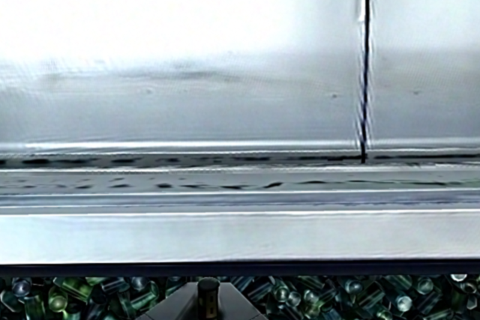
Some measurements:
I'm the arm. In my wrist camera, how far is the metal rail located at (263,222) above or below where I'm pointing?
0.7 inches up.
Give the lateral move that would center the gripper on the metal rail located at (263,222).
About 0.8 inches right, I think.
